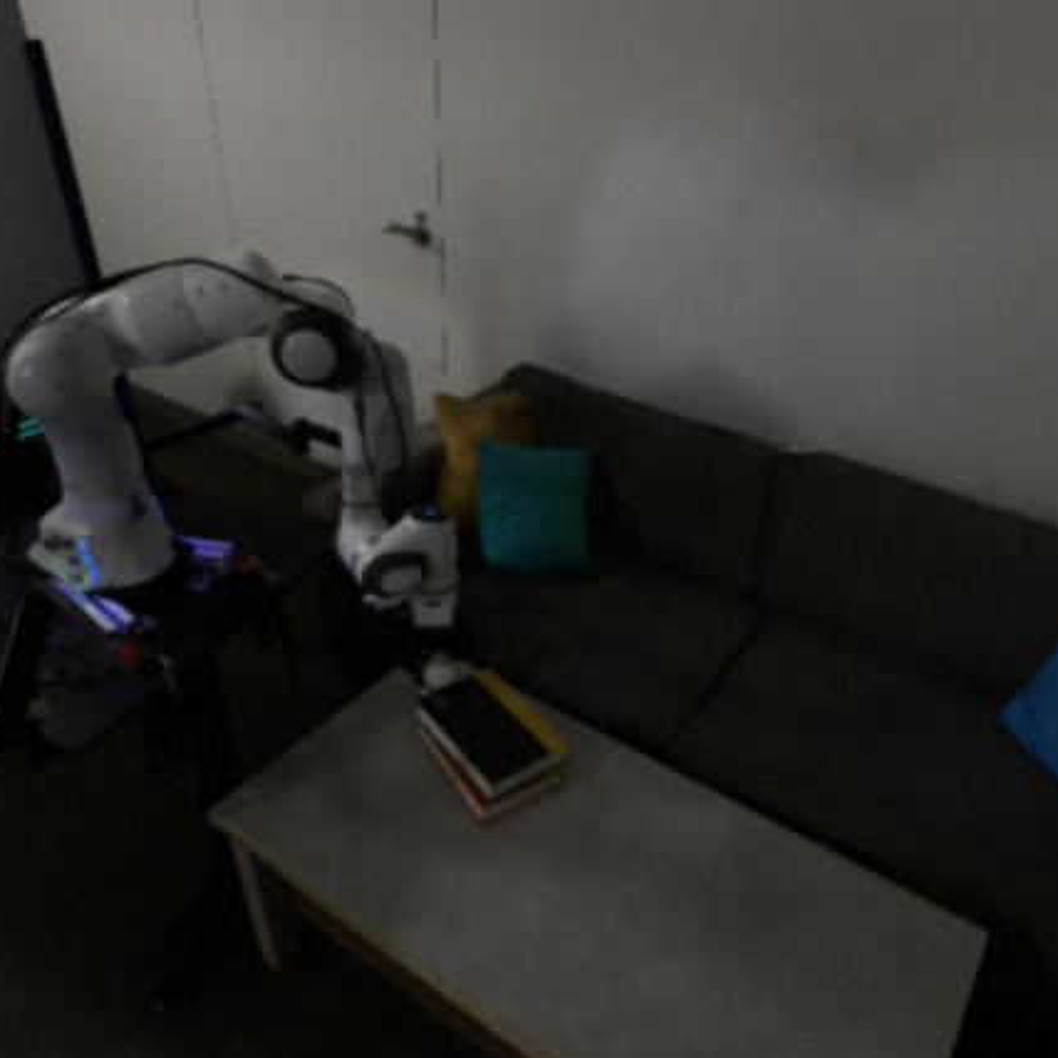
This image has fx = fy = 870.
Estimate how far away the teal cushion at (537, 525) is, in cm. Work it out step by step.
Real size ≈ 30.7 cm
Endpoints: (537, 445), (537, 577)
Size in the image = 577 - 445 = 132 px
Distance = focal length × real size / size in the image = 870 × 30.7 / 132 = 202.3 cm
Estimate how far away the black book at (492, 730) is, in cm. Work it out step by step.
Real size ≈ 16.4 cm
Endpoints: (455, 762), (525, 702)
Size in the image = √((525 - 455)² + (762 - 702)²) = 92 px
Distance = focal length × real size / size in the image = 870 × 16.4 / 92 = 155.1 cm
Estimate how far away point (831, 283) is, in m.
1.847
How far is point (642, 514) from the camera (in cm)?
208.7
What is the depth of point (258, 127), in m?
2.576
